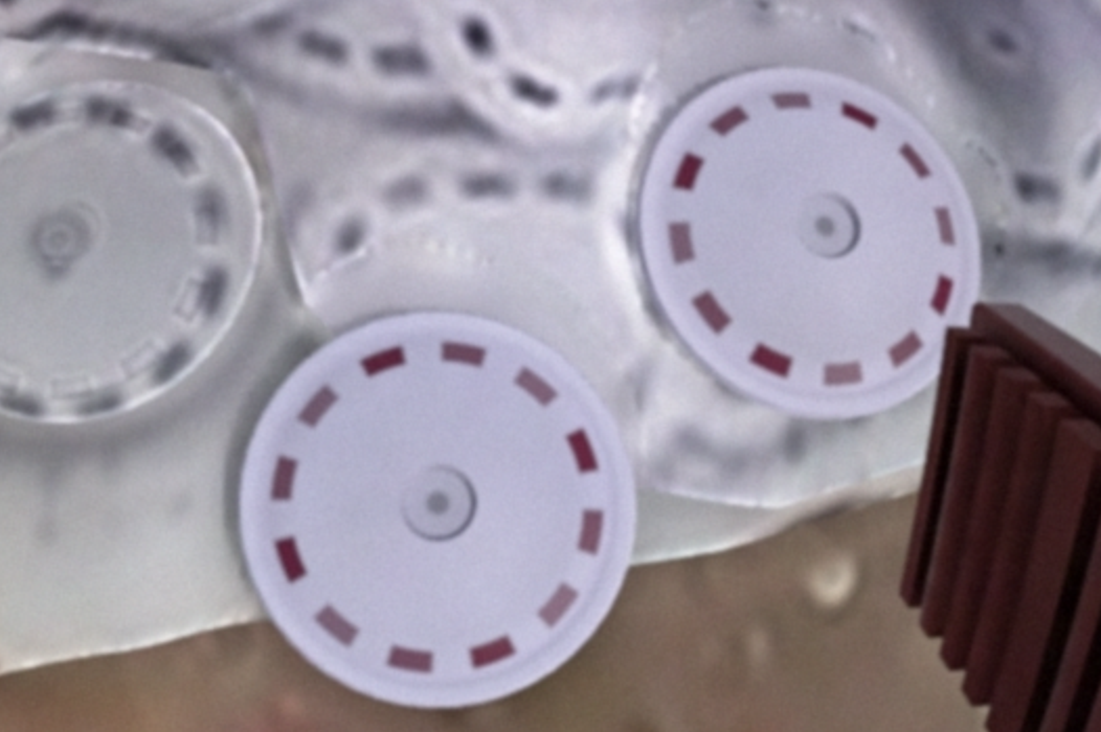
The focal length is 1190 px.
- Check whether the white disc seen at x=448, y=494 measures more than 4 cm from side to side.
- Yes
